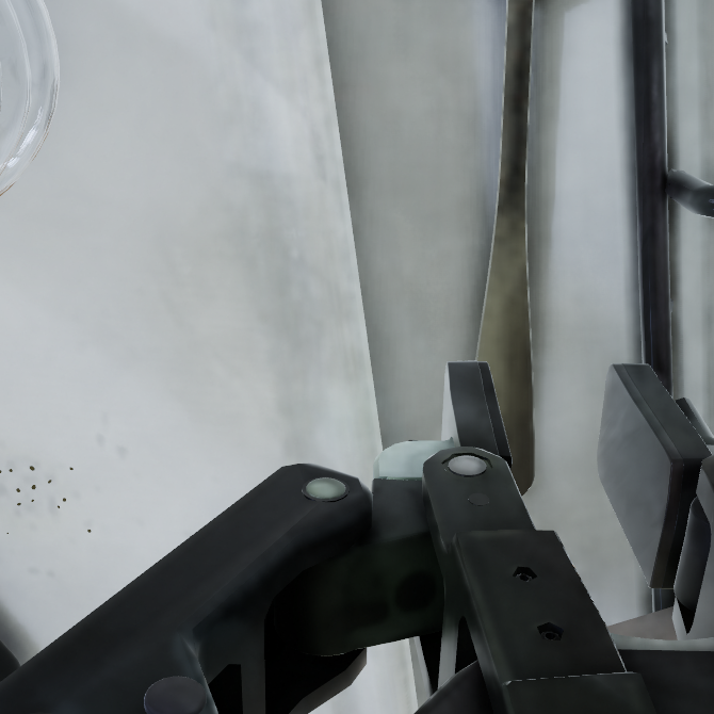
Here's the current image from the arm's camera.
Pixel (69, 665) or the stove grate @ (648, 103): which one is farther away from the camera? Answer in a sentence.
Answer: I think the stove grate @ (648, 103).
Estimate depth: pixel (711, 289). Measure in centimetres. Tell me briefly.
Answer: About 25.3 centimeters.
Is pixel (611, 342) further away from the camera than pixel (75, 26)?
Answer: yes
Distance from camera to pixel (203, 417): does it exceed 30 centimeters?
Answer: no
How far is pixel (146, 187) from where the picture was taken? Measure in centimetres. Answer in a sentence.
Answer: It's 19.6 centimeters away.
